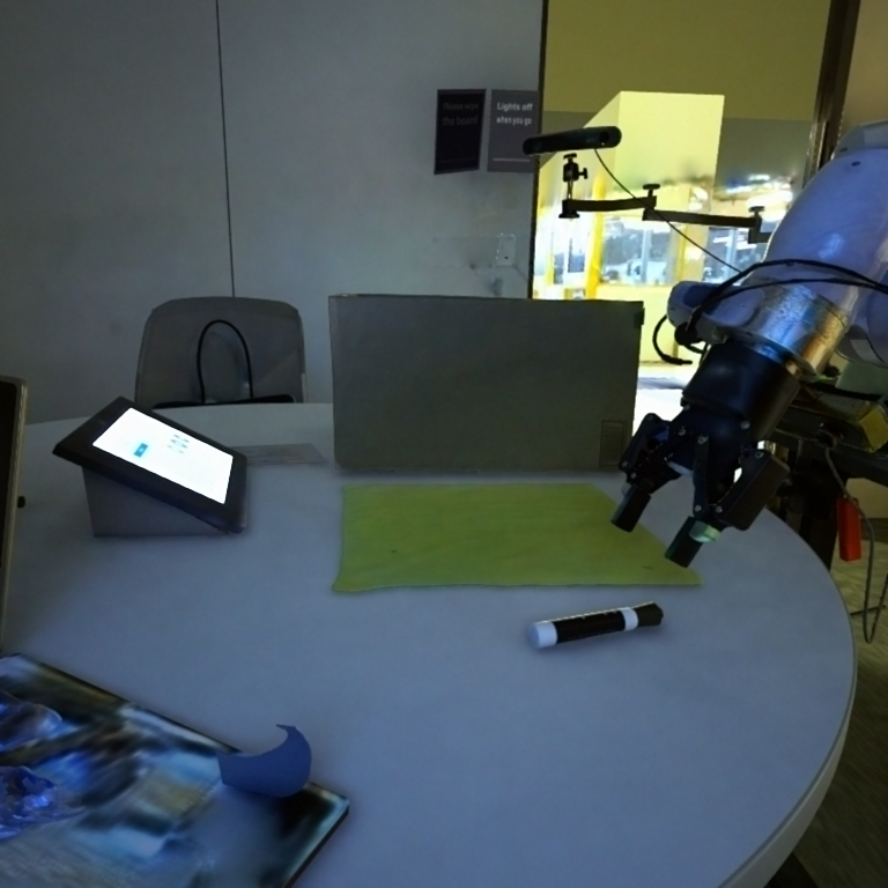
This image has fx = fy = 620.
Can you tell how far the cardboard box is from the camera (cm)? 92.3 cm
How wide is the cardboard box (cm)? 25.9 cm
Checking: how far is the cardboard box at (504, 364) from the printed card at (258, 454) (cm)? 42.9 cm
